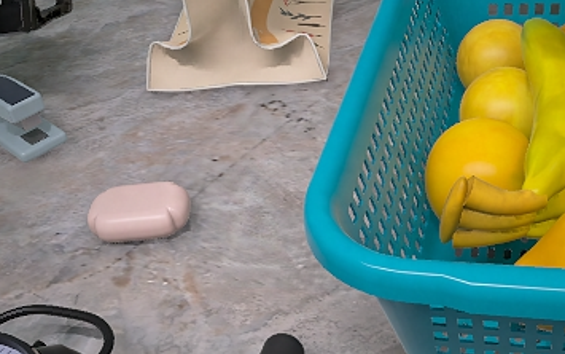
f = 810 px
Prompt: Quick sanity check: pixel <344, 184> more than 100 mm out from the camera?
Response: yes

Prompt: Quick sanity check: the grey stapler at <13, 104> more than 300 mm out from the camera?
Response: yes

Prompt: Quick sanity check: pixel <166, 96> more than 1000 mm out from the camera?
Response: no

